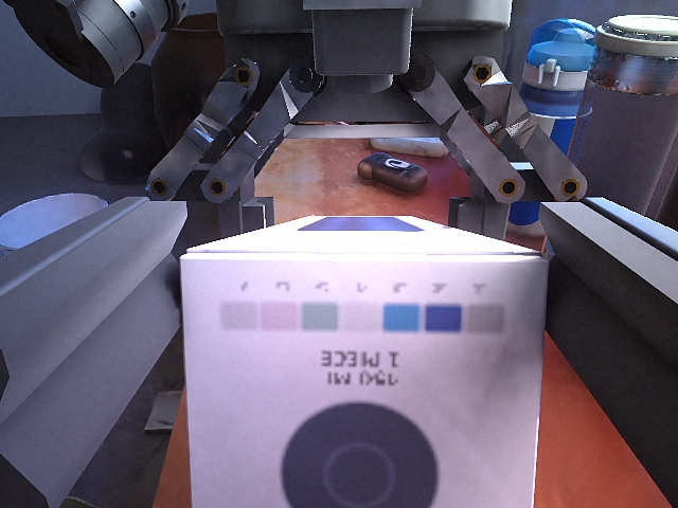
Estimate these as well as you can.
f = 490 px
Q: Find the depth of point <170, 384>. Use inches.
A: 47.9 in
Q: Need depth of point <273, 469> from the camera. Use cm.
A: 9.5 cm
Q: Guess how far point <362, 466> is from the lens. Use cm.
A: 9.5 cm
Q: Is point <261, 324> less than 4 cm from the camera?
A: No
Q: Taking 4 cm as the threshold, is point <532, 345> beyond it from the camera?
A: Yes
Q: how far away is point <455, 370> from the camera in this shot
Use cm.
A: 9.1 cm
